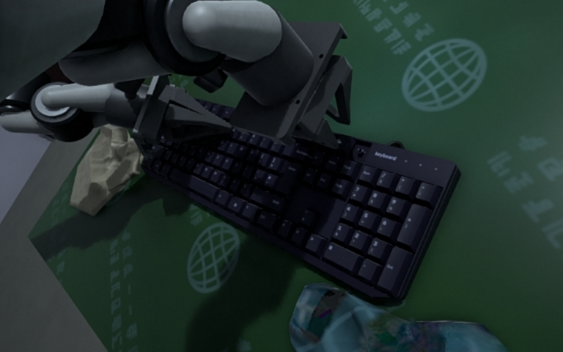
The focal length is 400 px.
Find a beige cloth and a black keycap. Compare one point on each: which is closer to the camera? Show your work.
Beige cloth: pixel (99, 163), depth ≈ 67.7 cm
Black keycap: pixel (346, 144), depth ≈ 39.4 cm
Comparison: 39.4 < 67.7
Closer to the camera: black keycap
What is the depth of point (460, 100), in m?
0.373
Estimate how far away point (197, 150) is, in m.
0.533
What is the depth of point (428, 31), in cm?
42.5
